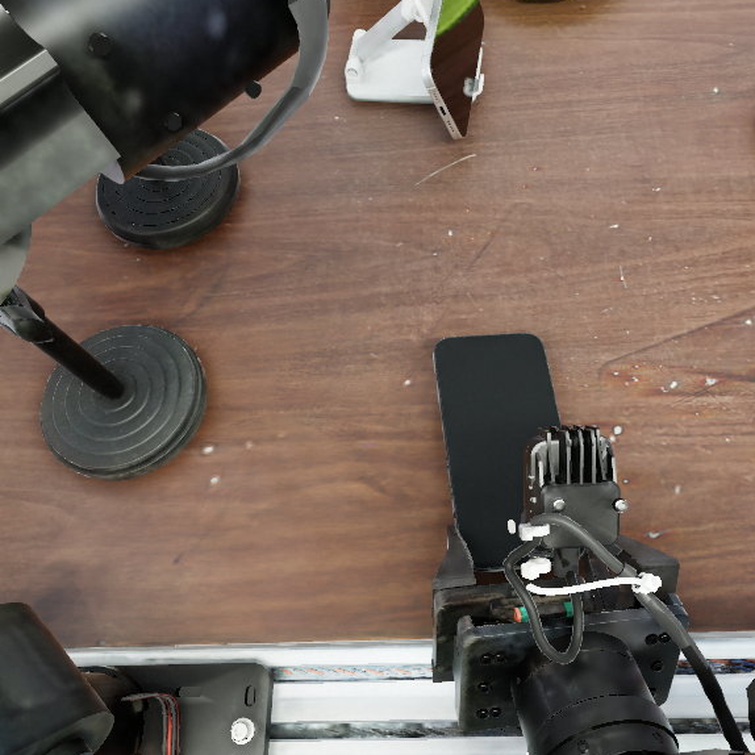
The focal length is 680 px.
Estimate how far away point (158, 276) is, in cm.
52.1
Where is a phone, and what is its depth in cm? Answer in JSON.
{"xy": [447, 30], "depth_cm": 50.7}
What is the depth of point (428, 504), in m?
0.436
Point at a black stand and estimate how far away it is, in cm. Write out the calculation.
Position in the image: (92, 430)
Endpoints: (70, 469), (112, 327)
Apparent size = sqrt((112 - 70)^2 + (469 - 327)^2) = 148 px
Actual size: about 10.3 cm
Depth = focal length * actual size / apparent size = 680 * 10.3 / 148 = 47.3 cm
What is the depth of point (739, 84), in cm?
55.4
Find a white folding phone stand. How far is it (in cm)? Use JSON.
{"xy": [382, 67], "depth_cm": 57.7}
